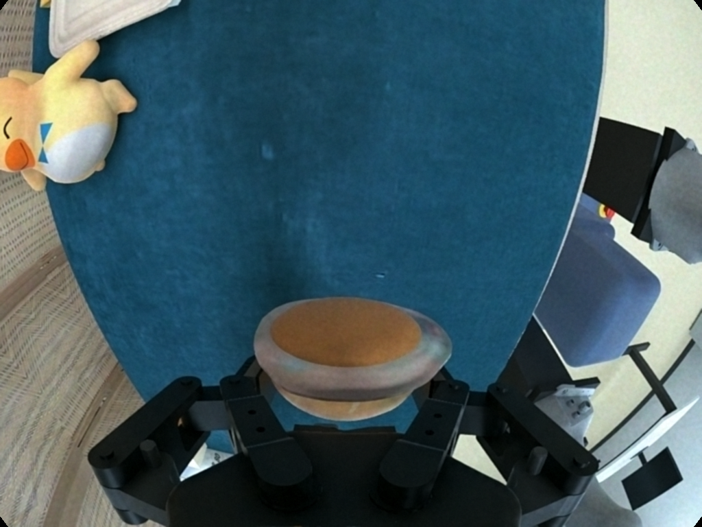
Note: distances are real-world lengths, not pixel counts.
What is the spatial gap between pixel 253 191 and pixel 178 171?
0.087 metres

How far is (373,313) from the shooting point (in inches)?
5.27

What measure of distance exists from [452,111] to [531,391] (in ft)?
1.749

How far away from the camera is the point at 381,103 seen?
235 mm

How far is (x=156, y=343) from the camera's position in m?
0.397

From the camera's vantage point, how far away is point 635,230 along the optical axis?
0.940 ft

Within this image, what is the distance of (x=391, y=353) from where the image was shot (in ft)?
0.347

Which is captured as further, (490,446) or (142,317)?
(142,317)

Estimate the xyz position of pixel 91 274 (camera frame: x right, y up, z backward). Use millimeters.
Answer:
(-390, -17, -329)

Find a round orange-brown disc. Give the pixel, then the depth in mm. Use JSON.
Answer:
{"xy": [319, 377], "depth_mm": 94}

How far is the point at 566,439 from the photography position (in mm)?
61

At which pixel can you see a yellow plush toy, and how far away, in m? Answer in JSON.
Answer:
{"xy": [57, 130], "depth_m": 0.146}

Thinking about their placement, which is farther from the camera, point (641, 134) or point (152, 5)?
point (641, 134)

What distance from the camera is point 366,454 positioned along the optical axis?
2.66 inches

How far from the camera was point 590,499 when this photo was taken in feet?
0.864

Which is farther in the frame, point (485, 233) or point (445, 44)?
point (485, 233)

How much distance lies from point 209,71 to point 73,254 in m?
0.346

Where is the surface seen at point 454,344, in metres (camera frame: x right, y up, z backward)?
(0.146, -0.114, -0.391)

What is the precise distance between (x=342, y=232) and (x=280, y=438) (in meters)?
0.248
